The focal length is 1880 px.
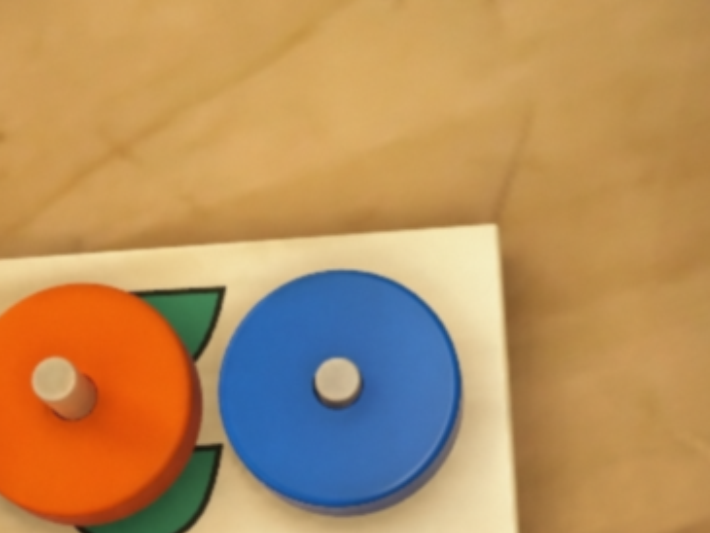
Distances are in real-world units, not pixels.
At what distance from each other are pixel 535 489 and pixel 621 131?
6.1 centimetres

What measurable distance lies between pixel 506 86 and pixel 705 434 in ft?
0.22

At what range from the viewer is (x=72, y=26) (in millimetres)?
328

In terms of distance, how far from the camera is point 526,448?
29.7 centimetres

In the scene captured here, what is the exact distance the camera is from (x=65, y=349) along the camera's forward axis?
0.29 metres

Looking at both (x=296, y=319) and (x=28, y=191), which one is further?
(x=28, y=191)

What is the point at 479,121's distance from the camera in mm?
314

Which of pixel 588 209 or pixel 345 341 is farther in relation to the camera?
pixel 588 209

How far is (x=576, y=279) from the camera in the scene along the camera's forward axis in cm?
30.4

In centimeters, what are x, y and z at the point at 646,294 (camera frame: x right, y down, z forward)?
(4.7, 0.5, 30.2)

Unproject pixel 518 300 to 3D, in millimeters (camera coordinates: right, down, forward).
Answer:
(26, 6, 304)

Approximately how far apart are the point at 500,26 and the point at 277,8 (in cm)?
3.9

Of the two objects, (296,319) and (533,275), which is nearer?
(296,319)

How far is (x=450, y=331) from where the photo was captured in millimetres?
291

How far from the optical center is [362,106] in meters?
0.32

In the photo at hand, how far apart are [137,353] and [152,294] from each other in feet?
0.05

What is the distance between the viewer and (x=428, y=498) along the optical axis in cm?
28.3
